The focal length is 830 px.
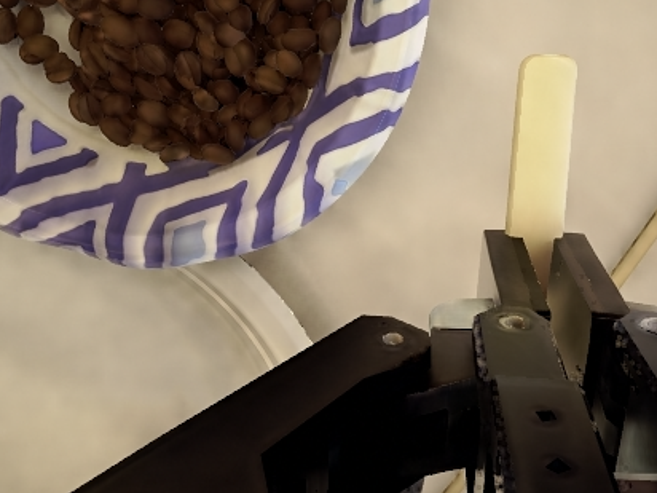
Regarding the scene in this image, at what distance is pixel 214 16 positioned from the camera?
0.230 m

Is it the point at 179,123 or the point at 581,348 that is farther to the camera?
the point at 179,123

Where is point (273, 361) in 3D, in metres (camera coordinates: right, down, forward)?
(-0.018, 0.038, 0.273)

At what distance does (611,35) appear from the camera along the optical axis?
0.784 ft

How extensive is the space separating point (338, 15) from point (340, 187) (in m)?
0.046

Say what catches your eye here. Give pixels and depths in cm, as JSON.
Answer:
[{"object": "spoon", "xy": [538, 209], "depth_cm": 15.7}]

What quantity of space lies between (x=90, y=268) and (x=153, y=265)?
0.056 metres

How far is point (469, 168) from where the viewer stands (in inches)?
10.19

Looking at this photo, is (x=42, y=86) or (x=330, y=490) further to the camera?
(x=42, y=86)

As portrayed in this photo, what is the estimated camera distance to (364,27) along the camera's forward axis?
0.211 meters

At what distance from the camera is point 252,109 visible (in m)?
0.235

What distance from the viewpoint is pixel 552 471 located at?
85mm

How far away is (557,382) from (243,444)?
0.127ft

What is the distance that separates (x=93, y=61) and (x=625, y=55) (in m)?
0.154

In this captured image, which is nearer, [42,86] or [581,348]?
[581,348]

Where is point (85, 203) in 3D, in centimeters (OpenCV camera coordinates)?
(-6.9, -1.2, 23.6)

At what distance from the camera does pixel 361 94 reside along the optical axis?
212mm

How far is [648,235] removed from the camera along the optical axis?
0.261m
